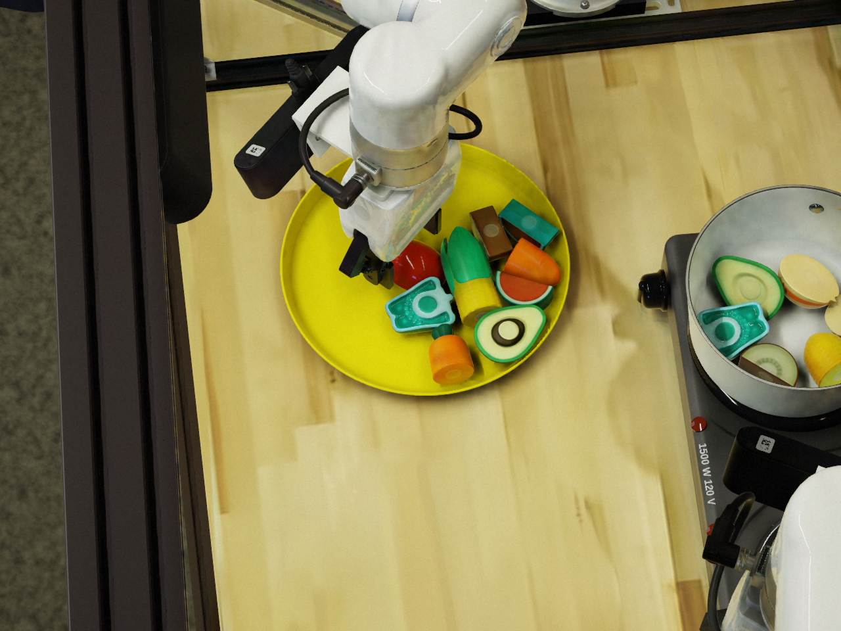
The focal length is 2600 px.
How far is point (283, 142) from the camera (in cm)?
209.8
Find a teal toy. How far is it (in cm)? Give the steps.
Location: (423, 308)
Opposite edges: (391, 322), (452, 295)
Apparent size = sqrt((452 - 391)**2 + (322 - 295)**2) = 67 px
Physical size ~ 5.7 cm
Depth = focal length * physical size / apparent size = 2600 * 5.7 / 67 = 221.2 cm
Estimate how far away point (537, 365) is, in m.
2.218
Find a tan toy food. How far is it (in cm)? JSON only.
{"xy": [804, 291], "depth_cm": 212.2}
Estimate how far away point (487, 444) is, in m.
2.185
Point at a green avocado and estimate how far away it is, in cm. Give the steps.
Location: (507, 330)
Opposite edges: (475, 341), (543, 327)
Apparent size = sqrt((543 - 475)**2 + (341 - 327)**2) = 69 px
Physical size ~ 6.0 cm
Depth = focal length * physical size / apparent size = 2600 * 6.0 / 69 = 226.1 cm
